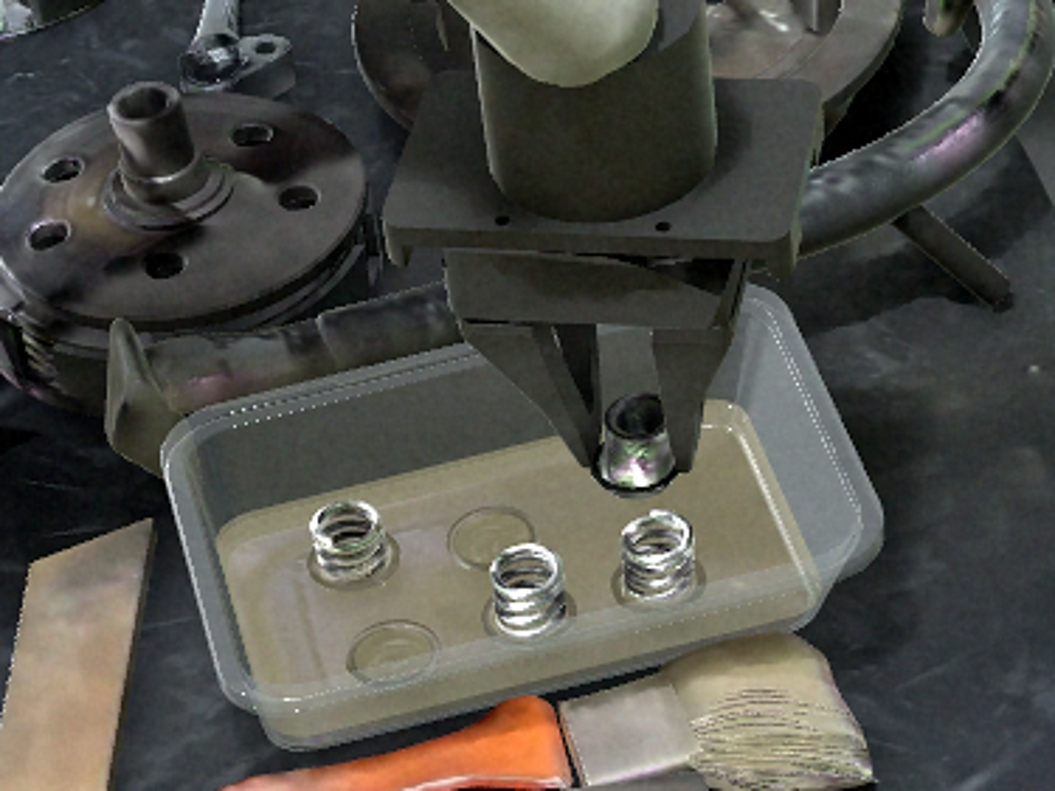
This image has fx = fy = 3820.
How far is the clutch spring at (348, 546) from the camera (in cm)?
100.5
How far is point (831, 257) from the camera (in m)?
1.104
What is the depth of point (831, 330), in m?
1.080
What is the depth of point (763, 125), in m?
0.953
